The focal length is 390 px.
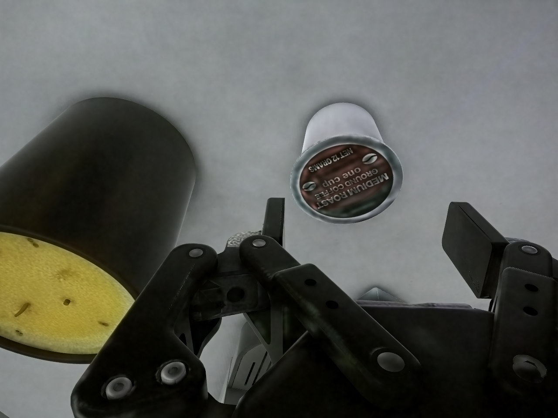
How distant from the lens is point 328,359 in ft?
0.263

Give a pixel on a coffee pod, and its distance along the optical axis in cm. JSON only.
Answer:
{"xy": [333, 156], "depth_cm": 16.6}

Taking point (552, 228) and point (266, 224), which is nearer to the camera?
point (266, 224)

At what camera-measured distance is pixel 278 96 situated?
198 mm

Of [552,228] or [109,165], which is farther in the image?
[552,228]

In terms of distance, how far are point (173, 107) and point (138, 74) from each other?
0.023 m

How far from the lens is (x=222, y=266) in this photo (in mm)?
117

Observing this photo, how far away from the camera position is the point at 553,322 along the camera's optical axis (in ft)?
0.267

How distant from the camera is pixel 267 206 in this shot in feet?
0.494

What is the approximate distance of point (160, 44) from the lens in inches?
7.28

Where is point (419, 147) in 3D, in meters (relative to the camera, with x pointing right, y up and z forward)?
(0.076, 0.034, 0.213)

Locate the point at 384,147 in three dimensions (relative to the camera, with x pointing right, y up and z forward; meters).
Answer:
(0.044, 0.026, 0.162)

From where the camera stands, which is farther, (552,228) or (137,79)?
(552,228)

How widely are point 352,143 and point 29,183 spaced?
124mm

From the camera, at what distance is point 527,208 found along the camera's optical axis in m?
0.236

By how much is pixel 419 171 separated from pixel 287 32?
0.107 metres

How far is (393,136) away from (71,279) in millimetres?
167

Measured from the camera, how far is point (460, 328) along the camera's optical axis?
0.292ft
